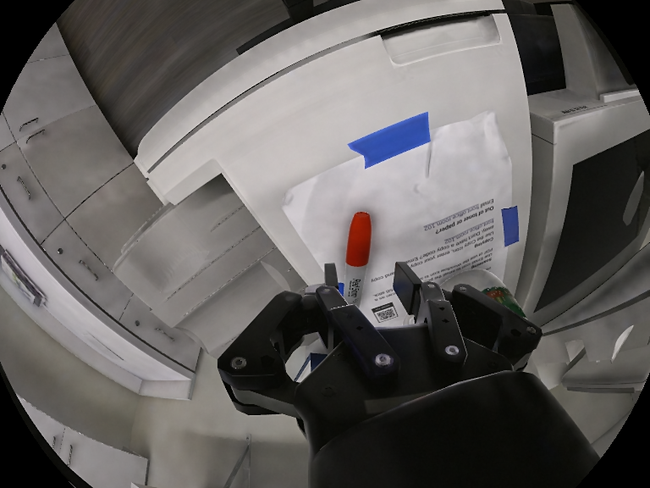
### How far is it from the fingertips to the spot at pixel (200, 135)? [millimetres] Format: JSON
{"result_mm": 163}

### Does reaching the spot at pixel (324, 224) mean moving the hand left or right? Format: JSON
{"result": "left"}

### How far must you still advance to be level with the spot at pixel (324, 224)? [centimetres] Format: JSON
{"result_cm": 5.1}

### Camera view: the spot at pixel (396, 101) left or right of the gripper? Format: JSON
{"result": "right"}

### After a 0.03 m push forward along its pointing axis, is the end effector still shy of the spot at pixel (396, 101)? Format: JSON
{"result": false}

